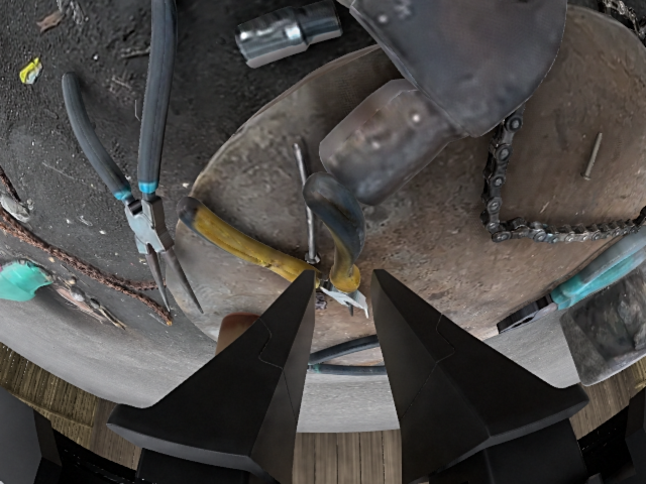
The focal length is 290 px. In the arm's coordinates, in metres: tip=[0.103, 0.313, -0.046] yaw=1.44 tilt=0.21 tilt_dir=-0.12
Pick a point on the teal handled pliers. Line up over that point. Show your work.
Teal handled pliers: pixel (632, 249)
Spot straight below the gripper: (343, 267)
Offset right in the image ≈ 0.222 m
Offset up in the image ≈ -0.009 m (measured parallel to the ground, though from here the point appears above the landing spot)
Image right, in the arm's axes = (cos(yaw), sin(yaw)) = (cos(1.44), sin(1.44)) = (0.130, 0.991)
Image up, in the arm's axes = (-sin(yaw), cos(yaw)) = (-0.991, 0.130)
Move = offset right * image right + offset up * image up = 0.222 * (0.130, 0.991) + (-0.009) * (-0.991, 0.130) = (0.038, 0.219) m
Target = tip + move = (0.103, 0.313) + (0.038, 0.219) = (0.141, 0.532) m
Distance to move = sqrt(0.038^2 + 0.219^2) = 0.222 m
Lined up already (within 0.02 m)? 0.222 >= 0.02, so no
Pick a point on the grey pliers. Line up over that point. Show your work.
Grey pliers: pixel (150, 214)
Spot straight below the gripper: (343, 267)
Offset right in the image ≈ -0.091 m
Offset up in the image ≈ 0.004 m
Image right, in the arm's axes = (cos(yaw), sin(yaw)) = (cos(1.44), sin(1.44)) = (0.130, 0.991)
Image up, in the arm's axes = (-sin(yaw), cos(yaw)) = (-0.991, 0.130)
Move = offset right * image right + offset up * image up = -0.091 * (0.130, 0.991) + 0.004 * (-0.991, 0.130) = (-0.016, -0.090) m
Target = tip + move = (0.103, 0.313) + (-0.016, -0.090) = (0.087, 0.223) m
Distance to move = sqrt((-0.016)^2 + (-0.090)^2) = 0.091 m
Lined up already (within 0.02 m)? 0.091 >= 0.02, so no
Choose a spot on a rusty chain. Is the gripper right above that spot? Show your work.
Rusty chain: pixel (125, 282)
Spot straight below the gripper: (343, 267)
Offset right in the image ≈ -0.259 m
Offset up in the image ≈ -0.175 m
Image right, in the arm's axes = (cos(yaw), sin(yaw)) = (cos(1.44), sin(1.44)) = (0.130, 0.991)
Image up, in the arm's axes = (-sin(yaw), cos(yaw)) = (-0.991, 0.130)
Move = offset right * image right + offset up * image up = -0.259 * (0.130, 0.991) + (-0.175) * (-0.991, 0.130) = (0.140, -0.279) m
Target = tip + move = (0.103, 0.313) + (0.140, -0.279) = (0.243, 0.034) m
Distance to move = sqrt(0.140^2 + (-0.279)^2) = 0.312 m
Lined up (within 0.02 m)? 0.312 >= 0.02, so no
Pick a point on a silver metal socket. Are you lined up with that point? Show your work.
Silver metal socket: pixel (284, 26)
Spot straight below the gripper: (343, 267)
Offset right in the image ≈ -0.022 m
Offset up in the image ≈ 0.076 m
Image right, in the arm's axes = (cos(yaw), sin(yaw)) = (cos(1.44), sin(1.44)) = (0.130, 0.991)
Image up, in the arm's axes = (-sin(yaw), cos(yaw)) = (-0.991, 0.130)
Move = offset right * image right + offset up * image up = -0.022 * (0.130, 0.991) + 0.076 * (-0.991, 0.130) = (-0.078, -0.012) m
Target = tip + move = (0.103, 0.313) + (-0.078, -0.012) = (0.025, 0.301) m
Distance to move = sqrt((-0.078)^2 + (-0.012)^2) = 0.079 m
Lined up (within 0.02 m)? 0.079 >= 0.02, so no
